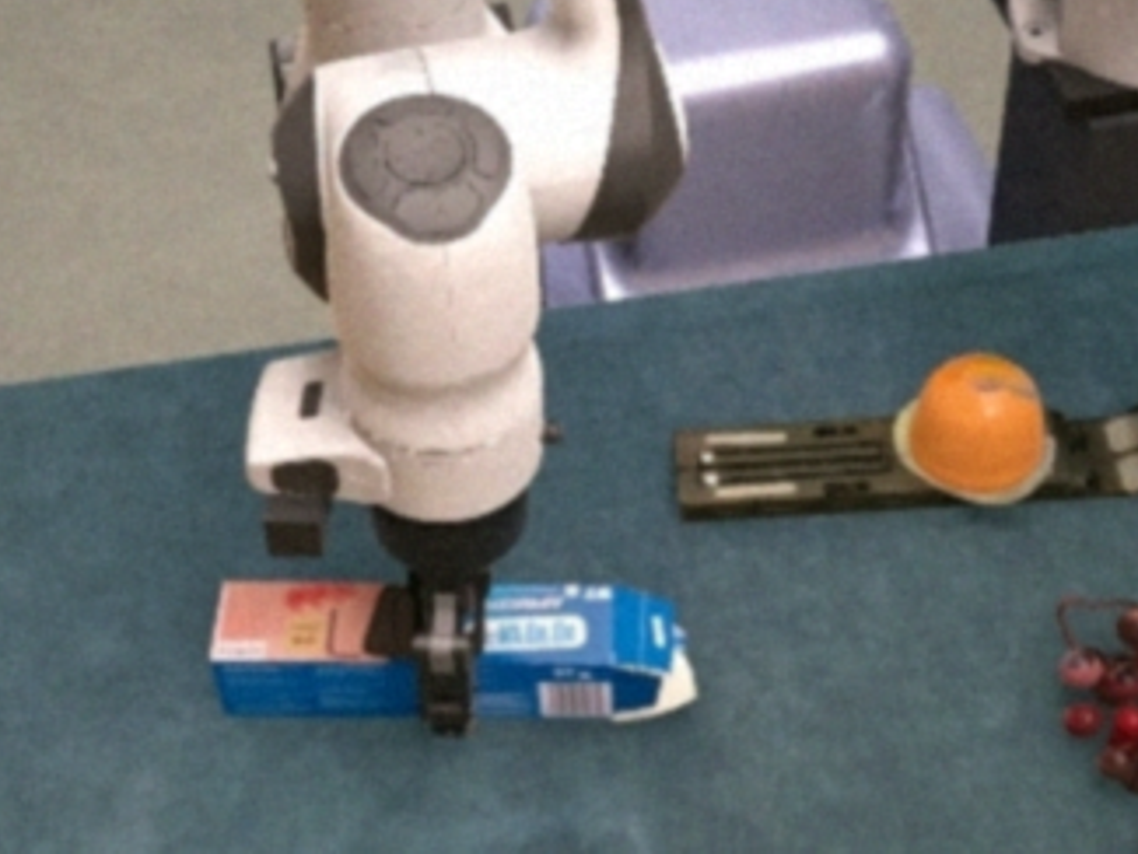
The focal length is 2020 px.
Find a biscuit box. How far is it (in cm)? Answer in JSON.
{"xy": [271, 652], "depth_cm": 101.0}
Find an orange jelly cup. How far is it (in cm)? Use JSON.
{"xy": [968, 446], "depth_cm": 105.6}
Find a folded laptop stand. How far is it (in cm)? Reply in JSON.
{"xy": [842, 474], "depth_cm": 109.4}
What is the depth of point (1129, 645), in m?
0.99
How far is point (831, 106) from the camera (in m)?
1.35
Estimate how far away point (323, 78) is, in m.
0.88
